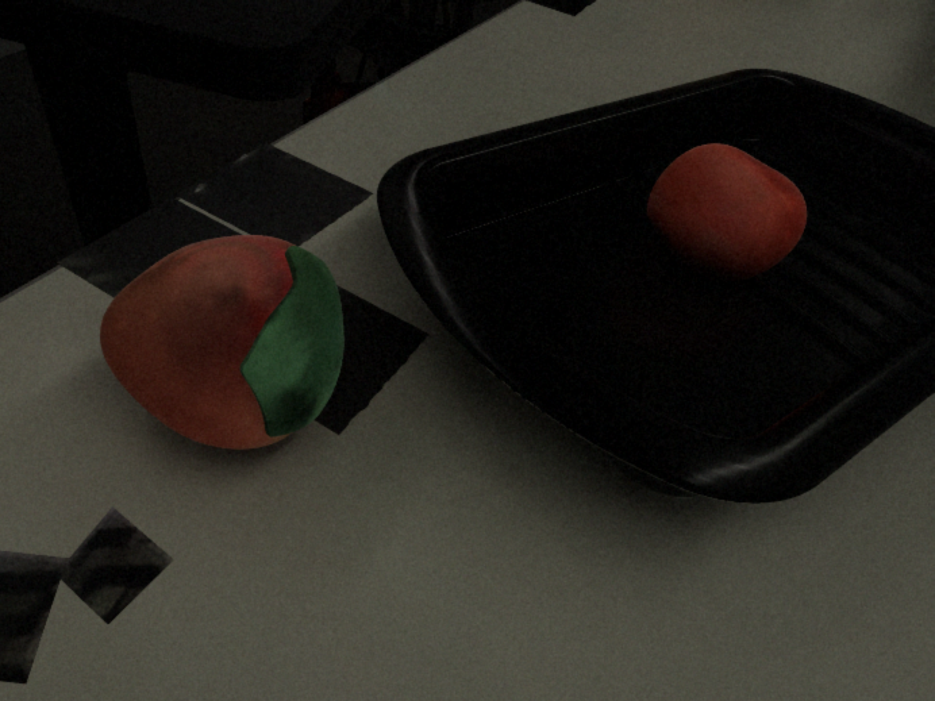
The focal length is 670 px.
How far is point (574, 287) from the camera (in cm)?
22.8
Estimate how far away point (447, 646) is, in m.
0.14
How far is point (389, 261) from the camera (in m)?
0.23
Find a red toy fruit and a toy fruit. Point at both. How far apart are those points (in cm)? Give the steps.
Red toy fruit: at (743, 204), depth ≈ 21.4 cm
Toy fruit: at (234, 328), depth ≈ 14.0 cm
Gap in the image plane ≈ 15.0 cm
Depth gap = 21.4 - 14.0 = 7.4 cm
Straight-line distance = √(gap in the image plane² + depth gap²) = √(15.0² + 7.4²) = 16.7 cm
